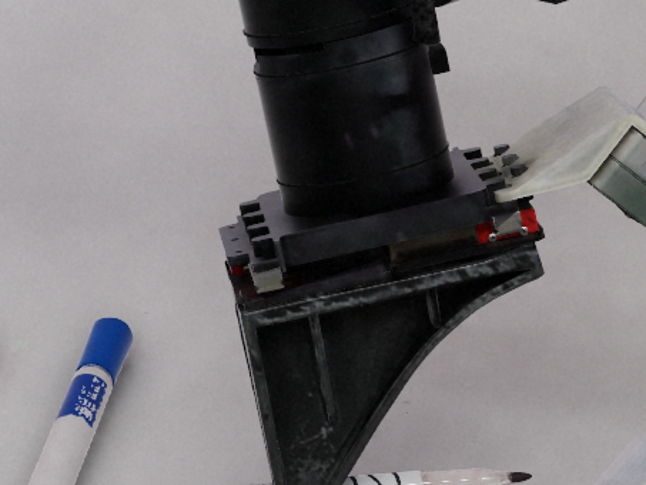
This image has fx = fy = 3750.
Prompt: I need to know which of the white pen at <73, 420> and point <499, 76> is farther from the camera.
Response: point <499, 76>

Prompt: Please estimate how far the white pen at <73, 420> lies from point <499, 76>.
Response: about 33 cm

Prompt: Point <131, 373> — depth?
Response: about 141 cm

Prompt: How far does the camera sit from point <106, 123>?
Response: about 156 cm

Prompt: How far is point <595, 206> from me, looking through this camera?
Response: about 152 cm

Prompt: Say the depth of point <146, 437>.
Response: about 137 cm

Prompt: What is the distance between the camera and point <388, 231>?
Response: about 120 cm

